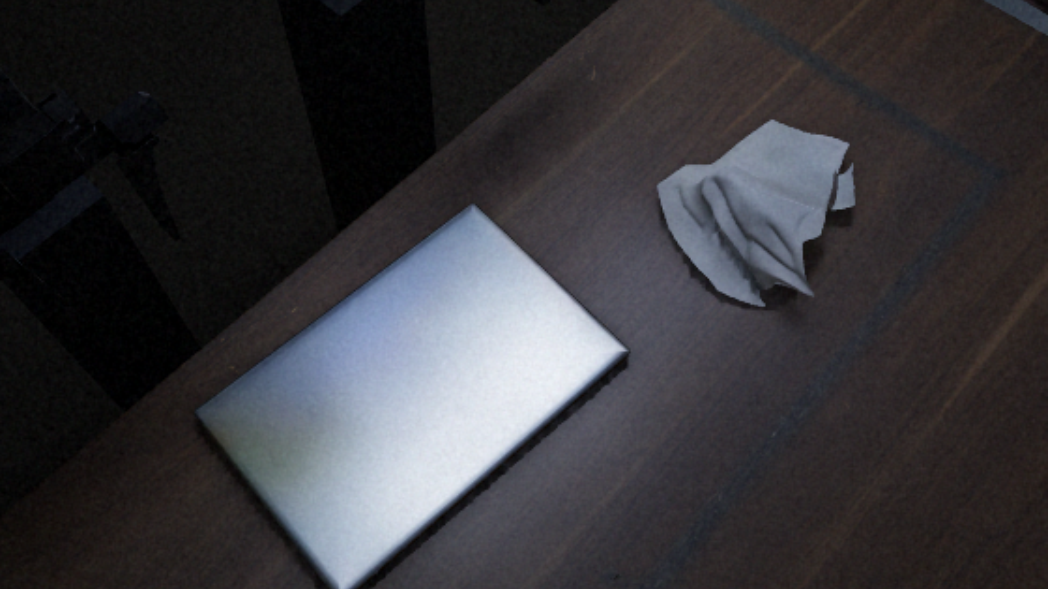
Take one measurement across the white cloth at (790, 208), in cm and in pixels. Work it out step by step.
Actual size ≈ 19.9 cm
Endpoints: (692, 260), (853, 176)
Size in the image = √((853 - 692)² + (260 - 176)²) = 182 px
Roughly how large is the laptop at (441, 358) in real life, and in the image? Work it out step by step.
Actual size ≈ 35.9 cm
Endpoints: (266, 508), (546, 269)
Size in the image = √((546 - 266)² + (508 - 269)²) = 368 px
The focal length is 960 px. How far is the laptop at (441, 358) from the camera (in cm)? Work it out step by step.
Distance from the camera = focal length × actual size / size in the image = 960 × 35.9 / 368 = 93.7 cm
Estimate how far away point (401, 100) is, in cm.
141.1
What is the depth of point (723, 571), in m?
0.846
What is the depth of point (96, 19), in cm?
237.3
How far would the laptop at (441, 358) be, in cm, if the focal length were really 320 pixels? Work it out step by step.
Distance from the camera = focal length × actual size / size in the image = 320 × 35.9 / 368 = 31.2 cm
